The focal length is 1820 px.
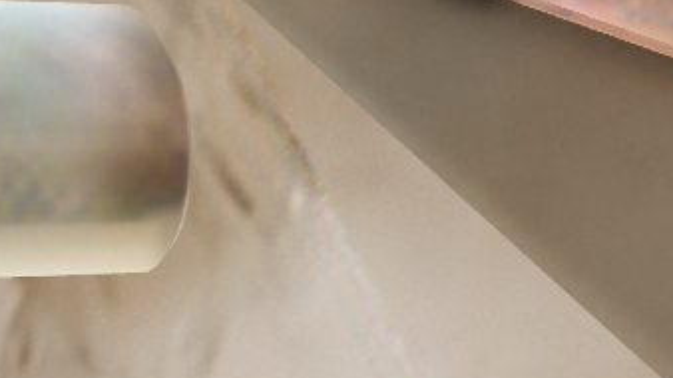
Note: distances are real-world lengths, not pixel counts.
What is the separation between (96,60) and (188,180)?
0.017 meters

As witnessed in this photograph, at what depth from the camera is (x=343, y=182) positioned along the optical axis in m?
0.327

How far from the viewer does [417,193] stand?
1.035 feet

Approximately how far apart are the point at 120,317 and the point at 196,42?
0.185ft

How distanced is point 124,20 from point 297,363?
0.415 feet

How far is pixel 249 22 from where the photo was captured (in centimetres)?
35.1

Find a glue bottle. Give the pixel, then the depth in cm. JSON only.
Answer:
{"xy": [96, 178], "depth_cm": 20.0}

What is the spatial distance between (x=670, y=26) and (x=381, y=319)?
12.2cm

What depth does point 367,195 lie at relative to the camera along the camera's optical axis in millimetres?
322

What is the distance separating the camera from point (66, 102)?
19.8 centimetres

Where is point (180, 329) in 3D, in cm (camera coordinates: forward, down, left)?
(34.4, 2.7, 3.0)

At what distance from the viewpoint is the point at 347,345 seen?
0.317 m

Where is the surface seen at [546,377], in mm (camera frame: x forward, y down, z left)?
(290, 30, -33)

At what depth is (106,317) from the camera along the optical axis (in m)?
0.357

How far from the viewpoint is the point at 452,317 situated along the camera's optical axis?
0.305 metres
